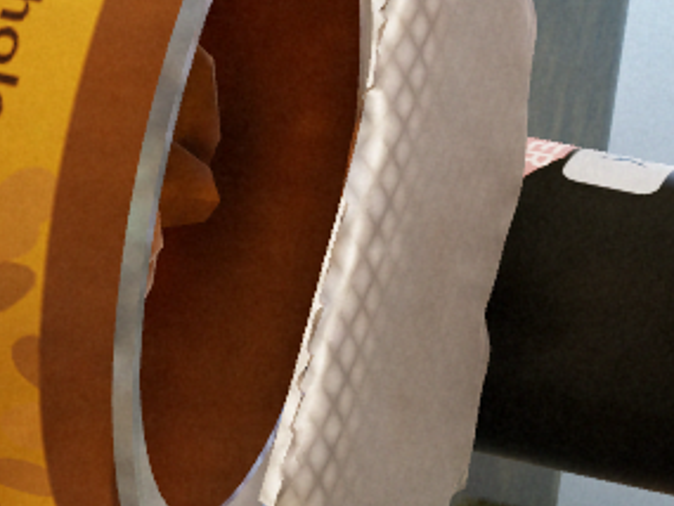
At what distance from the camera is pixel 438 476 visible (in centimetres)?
63.7

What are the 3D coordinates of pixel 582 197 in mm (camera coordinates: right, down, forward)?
(30, -7, 674)

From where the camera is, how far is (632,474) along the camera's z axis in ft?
2.220

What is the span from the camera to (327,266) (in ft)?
1.976

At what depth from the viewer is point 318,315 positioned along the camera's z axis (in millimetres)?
603

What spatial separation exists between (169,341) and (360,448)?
1.14 inches

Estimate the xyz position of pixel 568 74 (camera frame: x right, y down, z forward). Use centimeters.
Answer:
(4.0, -3.1, 95.9)

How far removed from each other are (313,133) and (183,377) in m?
0.031

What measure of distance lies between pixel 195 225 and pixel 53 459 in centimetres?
7.5

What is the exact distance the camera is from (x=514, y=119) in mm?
639

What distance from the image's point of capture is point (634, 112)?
1.476 metres

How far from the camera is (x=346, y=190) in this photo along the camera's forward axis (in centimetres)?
60.5

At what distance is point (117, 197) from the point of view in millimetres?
546

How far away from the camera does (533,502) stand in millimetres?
995

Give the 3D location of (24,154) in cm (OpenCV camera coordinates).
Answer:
(-3.1, -1.0, 54.9)
